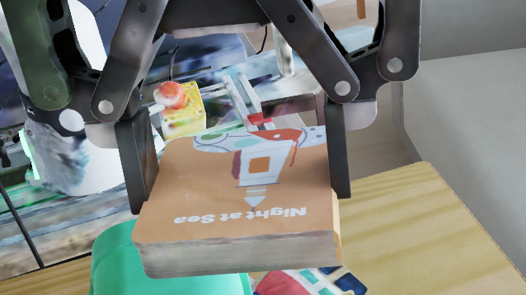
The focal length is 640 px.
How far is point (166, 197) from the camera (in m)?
0.24
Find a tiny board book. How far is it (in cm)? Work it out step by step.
Pixel: (251, 206)
Endpoints: (141, 209), (337, 195)
Span in pixels = sqrt((337 - 141)^2 + (209 - 195)^2) = 196 px
Actual span: about 7.2 cm
Distance = focal length * actual span / span in pixels = 640 * 7.2 / 196 = 23.5 cm
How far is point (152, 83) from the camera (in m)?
1.04
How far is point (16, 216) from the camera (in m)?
0.70
